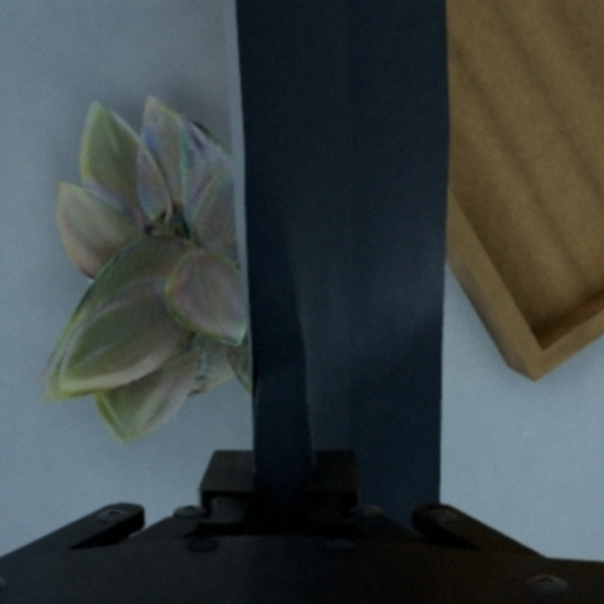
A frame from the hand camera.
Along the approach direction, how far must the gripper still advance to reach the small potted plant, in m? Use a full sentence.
Along the tool axis, the small potted plant sits beyond the tool tip by 0.176 m.
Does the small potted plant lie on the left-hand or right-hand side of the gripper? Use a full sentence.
Horizontally, the small potted plant is offset from the gripper to the left.
